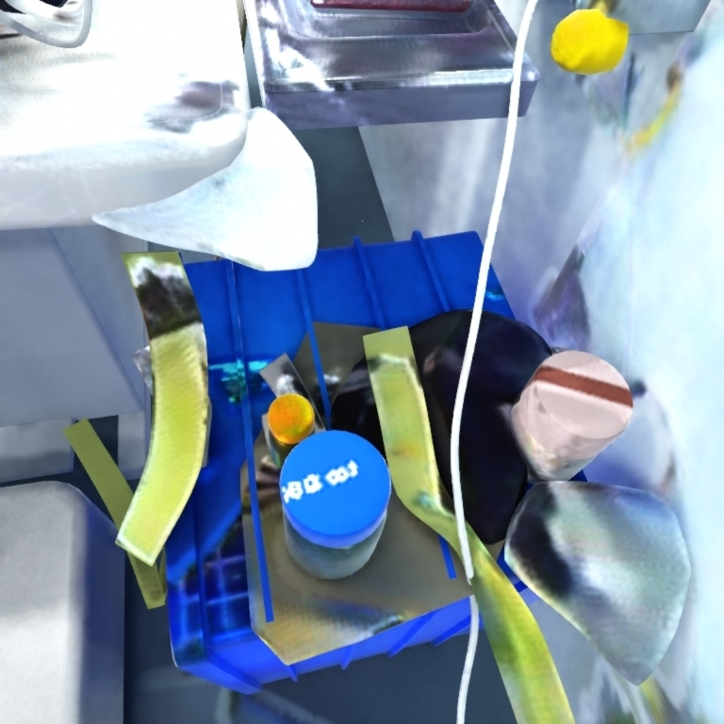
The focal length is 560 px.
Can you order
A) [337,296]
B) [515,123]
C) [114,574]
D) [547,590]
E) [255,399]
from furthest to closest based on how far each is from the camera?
[114,574] → [337,296] → [255,399] → [547,590] → [515,123]

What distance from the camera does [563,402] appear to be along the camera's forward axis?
17.73 inches

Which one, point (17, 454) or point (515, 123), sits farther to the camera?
point (17, 454)

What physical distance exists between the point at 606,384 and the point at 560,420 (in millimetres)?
56

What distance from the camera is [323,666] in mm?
853

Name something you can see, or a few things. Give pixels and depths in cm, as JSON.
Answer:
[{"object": "white cable", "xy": [494, 216], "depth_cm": 40.8}, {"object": "pale pink container", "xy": [570, 398], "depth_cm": 45.2}, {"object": "silvery grey packet", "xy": [611, 548], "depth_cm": 48.7}]

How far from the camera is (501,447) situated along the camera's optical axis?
0.503m

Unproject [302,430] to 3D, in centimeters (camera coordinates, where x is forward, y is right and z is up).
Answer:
(43.9, -4.7, -5.3)

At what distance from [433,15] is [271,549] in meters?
0.455

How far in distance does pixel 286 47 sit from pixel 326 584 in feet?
1.316

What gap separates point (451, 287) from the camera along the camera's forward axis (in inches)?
25.65

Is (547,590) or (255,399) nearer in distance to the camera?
(547,590)

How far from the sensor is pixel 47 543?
28.16 inches

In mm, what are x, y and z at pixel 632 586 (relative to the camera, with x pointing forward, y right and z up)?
(484, 232, -193)

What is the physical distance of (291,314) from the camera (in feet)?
1.994

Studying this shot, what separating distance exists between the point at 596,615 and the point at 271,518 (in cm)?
28.5

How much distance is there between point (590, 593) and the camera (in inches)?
18.74

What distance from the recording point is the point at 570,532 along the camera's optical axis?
48.5 cm
